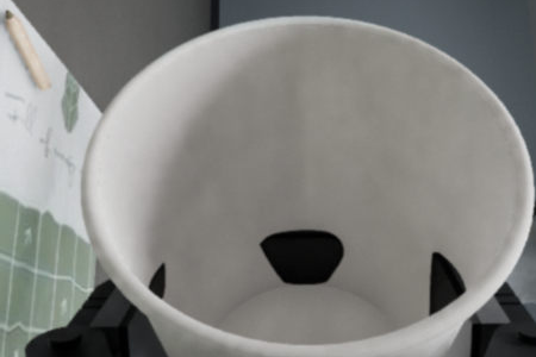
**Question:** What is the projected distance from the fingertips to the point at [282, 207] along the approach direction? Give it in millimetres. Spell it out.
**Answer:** Twenty-one millimetres.

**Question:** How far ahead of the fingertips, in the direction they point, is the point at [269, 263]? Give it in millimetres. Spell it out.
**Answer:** Twenty-seven millimetres.

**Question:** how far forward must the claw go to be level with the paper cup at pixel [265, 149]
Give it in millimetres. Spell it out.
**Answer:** Thirteen millimetres.

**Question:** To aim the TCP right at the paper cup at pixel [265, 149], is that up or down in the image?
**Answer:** Up.

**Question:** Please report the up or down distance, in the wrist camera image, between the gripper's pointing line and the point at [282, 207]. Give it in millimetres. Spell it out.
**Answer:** Up by fourteen millimetres.

